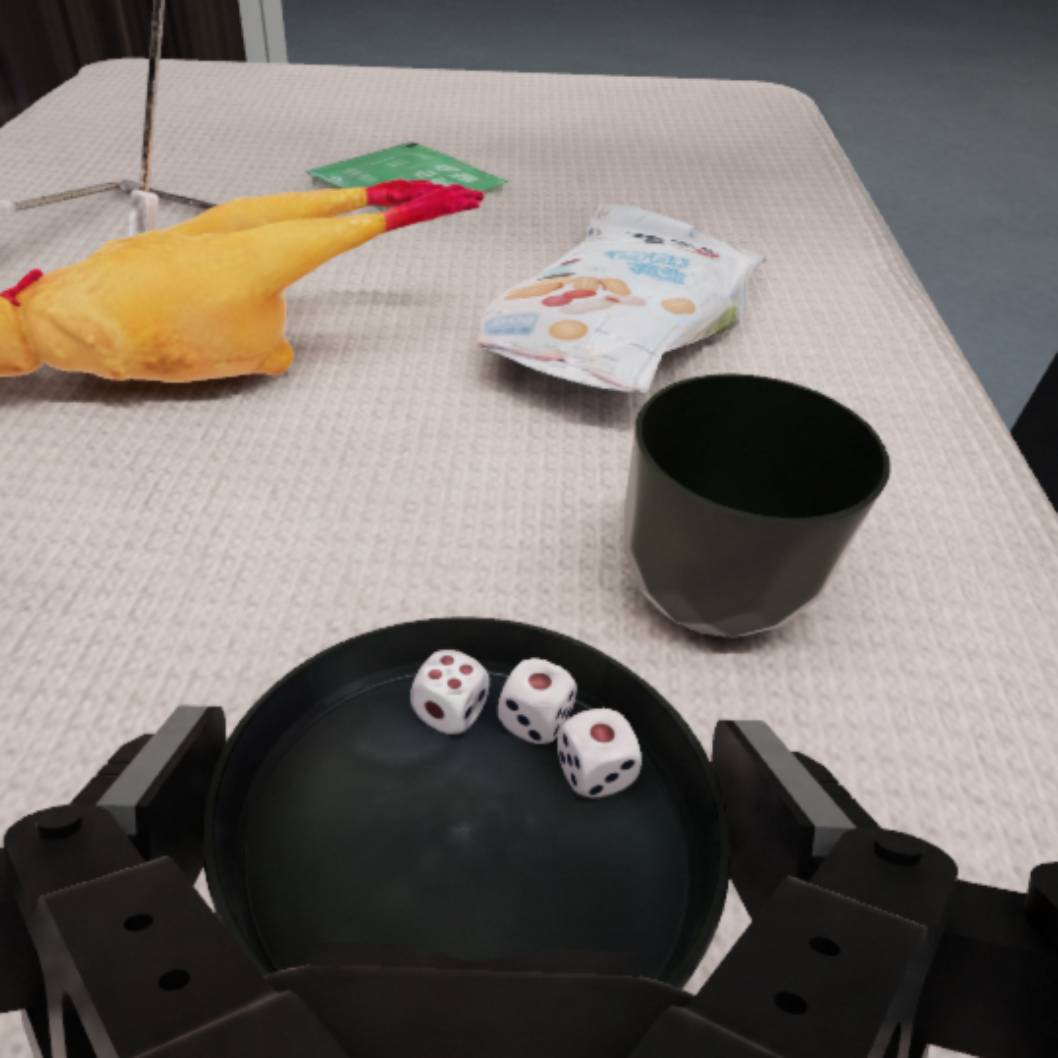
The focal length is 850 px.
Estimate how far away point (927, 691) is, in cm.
27.7
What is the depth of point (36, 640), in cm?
29.3
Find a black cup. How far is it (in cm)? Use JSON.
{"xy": [764, 511], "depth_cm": 31.3}
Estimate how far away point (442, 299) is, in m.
0.460
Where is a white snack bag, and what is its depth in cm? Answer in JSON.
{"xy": [642, 281], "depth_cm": 39.7}
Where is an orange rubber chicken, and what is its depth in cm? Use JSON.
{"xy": [214, 305], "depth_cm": 36.1}
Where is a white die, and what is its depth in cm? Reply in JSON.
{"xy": [436, 691], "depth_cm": 15.2}
